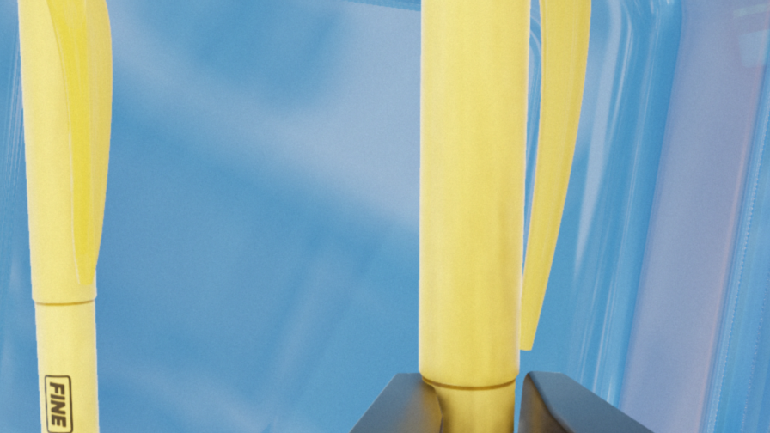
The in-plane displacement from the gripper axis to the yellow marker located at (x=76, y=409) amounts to 5.8 centimeters to the left and 2.7 centimeters down.
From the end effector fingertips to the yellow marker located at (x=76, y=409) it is 8.1 centimeters.
